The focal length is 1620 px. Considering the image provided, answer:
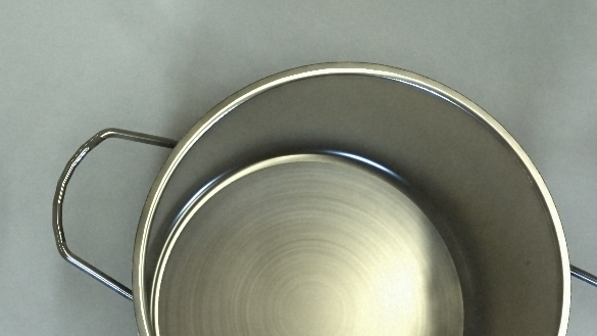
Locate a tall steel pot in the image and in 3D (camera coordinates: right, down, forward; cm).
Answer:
(281, 308), at (-0.4, 3.6, 41.1)

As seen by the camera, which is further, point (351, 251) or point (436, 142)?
point (351, 251)

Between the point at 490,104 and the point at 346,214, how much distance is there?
5.0 centimetres

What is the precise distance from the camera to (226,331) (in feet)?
1.34

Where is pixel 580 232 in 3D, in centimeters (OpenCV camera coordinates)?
(7.4, 1.7, 42.6)

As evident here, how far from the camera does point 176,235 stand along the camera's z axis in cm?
41.2

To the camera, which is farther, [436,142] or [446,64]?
[446,64]

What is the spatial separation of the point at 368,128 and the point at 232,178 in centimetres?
4.1

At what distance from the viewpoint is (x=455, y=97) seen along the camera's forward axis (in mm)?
356

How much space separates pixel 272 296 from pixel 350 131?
4.7 centimetres

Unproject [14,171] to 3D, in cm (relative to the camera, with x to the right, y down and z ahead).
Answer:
(-7.2, 0.1, 41.1)

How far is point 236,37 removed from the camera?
1.395 ft

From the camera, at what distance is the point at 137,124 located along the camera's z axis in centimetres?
41.7

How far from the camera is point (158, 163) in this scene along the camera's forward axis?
41.6 cm

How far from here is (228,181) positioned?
41.6cm

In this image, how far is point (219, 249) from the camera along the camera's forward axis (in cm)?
41.2

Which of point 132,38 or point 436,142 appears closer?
point 436,142
